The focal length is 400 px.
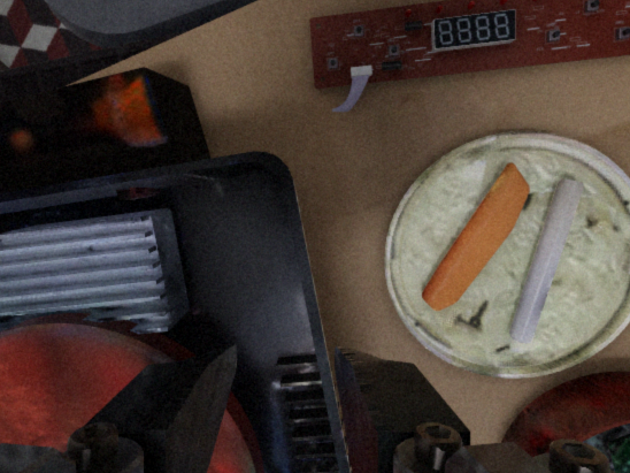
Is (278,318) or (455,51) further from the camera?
(455,51)

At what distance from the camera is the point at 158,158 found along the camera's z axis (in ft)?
0.660

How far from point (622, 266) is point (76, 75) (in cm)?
59.5

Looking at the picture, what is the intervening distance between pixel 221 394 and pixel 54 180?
0.178 m

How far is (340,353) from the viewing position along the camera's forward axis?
0.330ft

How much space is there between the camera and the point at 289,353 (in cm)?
20.3

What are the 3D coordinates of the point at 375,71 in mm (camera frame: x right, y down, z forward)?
(35, -97, 234)

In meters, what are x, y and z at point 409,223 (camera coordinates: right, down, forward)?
(0.059, -0.008, 0.253)

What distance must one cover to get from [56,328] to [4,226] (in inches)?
2.97

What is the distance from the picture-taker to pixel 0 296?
0.174 meters

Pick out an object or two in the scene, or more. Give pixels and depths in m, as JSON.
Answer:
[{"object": "orange stick", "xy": [474, 236], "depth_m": 0.237}, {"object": "pale grey cylinder", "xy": [555, 237], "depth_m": 0.236}]

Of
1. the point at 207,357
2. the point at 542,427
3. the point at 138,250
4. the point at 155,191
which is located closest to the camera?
the point at 207,357

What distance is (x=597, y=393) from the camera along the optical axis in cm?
24.8

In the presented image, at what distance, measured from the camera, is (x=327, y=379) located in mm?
157

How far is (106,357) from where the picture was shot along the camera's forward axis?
167 mm

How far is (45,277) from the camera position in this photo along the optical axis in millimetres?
168

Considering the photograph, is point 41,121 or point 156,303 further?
point 41,121

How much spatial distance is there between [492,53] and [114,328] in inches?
9.51
